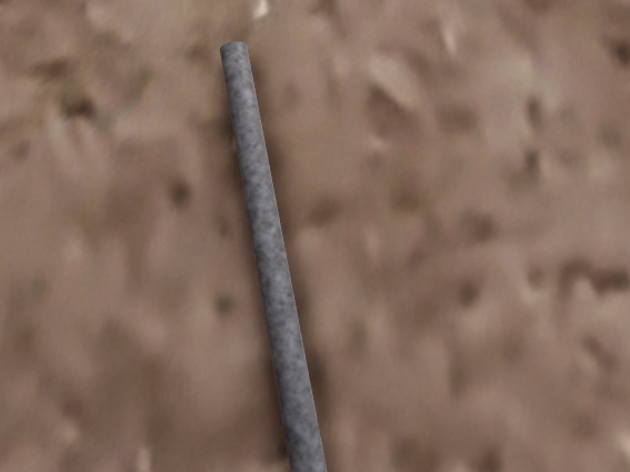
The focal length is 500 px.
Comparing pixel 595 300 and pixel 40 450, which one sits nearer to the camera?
pixel 40 450

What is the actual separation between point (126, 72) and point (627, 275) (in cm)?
18.3

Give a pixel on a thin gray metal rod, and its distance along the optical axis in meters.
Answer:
[300,454], 0.148 meters

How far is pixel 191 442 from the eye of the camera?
15.3 centimetres

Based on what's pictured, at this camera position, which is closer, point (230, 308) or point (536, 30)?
point (230, 308)

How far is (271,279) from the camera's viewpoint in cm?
15.5

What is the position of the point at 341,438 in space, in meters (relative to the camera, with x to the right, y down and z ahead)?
(0.006, 0.057, 0.157)

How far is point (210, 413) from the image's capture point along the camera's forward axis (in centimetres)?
15.5

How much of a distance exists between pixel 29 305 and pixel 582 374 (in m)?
0.172

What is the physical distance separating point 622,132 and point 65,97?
0.653ft

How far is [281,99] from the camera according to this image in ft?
0.570

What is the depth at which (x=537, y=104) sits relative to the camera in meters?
0.181

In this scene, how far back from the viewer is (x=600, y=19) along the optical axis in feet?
0.622

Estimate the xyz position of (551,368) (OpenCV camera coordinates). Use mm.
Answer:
(70, 38, 166)

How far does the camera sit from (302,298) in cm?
16.3

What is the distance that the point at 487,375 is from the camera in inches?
6.44

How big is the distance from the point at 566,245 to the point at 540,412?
0.170ft
